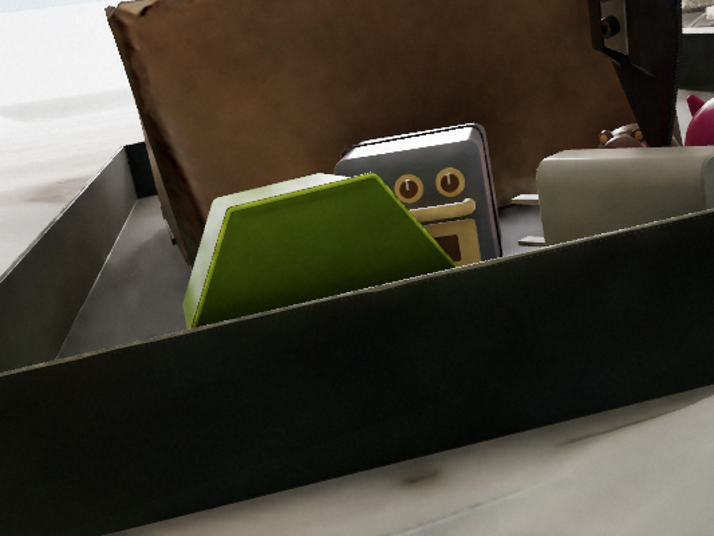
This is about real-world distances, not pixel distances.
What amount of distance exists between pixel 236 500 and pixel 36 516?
0.036 m

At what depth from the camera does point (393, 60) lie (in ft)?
1.012

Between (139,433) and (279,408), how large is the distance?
2.5cm

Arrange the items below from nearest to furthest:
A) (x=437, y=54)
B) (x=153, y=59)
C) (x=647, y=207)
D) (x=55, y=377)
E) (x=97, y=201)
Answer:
(x=55, y=377) → (x=647, y=207) → (x=153, y=59) → (x=437, y=54) → (x=97, y=201)

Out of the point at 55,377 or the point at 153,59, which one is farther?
the point at 153,59

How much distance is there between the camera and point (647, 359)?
0.174 m

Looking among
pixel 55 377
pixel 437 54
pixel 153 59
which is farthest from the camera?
pixel 437 54

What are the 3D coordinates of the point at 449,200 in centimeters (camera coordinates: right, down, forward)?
(2.6, -1.9, 25.5)

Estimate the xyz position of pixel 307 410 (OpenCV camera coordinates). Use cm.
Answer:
(-0.9, 2.6, 16.6)

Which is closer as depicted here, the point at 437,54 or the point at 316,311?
the point at 316,311

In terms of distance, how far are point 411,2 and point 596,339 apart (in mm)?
172

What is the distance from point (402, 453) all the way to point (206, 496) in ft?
0.123

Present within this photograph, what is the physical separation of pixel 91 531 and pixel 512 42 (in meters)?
0.224

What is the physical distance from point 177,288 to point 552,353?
0.181 m

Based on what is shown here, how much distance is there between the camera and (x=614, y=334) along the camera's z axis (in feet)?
0.562

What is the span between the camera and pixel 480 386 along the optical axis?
0.557 feet

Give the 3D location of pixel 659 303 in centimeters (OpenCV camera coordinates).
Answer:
(5.7, 0.7, 17.1)

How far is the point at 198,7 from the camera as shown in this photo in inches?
11.37

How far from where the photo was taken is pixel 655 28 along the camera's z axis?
23.2 cm

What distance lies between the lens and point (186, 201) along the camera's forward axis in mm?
302

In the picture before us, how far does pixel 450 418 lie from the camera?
0.171 meters

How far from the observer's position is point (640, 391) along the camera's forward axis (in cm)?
17.5

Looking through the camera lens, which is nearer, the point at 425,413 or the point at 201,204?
the point at 425,413
